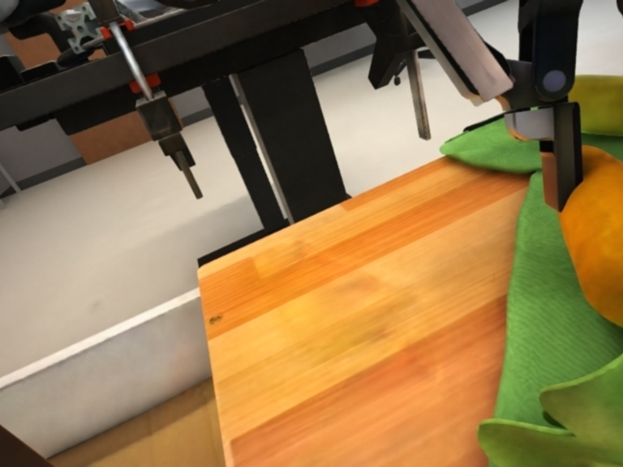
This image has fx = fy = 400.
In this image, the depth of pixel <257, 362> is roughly 17.5 centimetres.
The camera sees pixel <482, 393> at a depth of 13.2 centimetres.
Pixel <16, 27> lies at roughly 49.6 centimetres from the camera.
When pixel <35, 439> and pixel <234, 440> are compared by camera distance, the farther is pixel <35, 439>.
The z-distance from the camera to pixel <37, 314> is 153.3 centimetres.
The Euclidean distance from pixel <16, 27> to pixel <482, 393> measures 63.3 centimetres.
